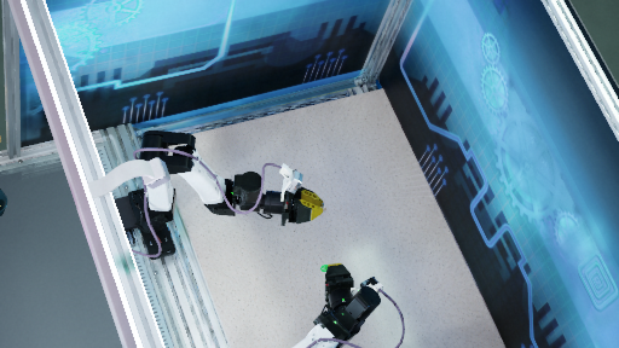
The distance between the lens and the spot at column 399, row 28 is 3.25 meters.
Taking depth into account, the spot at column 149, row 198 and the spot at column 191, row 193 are 0.27 meters apart.
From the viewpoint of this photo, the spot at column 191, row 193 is 3.16 meters away.
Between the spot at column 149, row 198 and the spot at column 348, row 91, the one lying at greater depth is the spot at column 348, row 91.
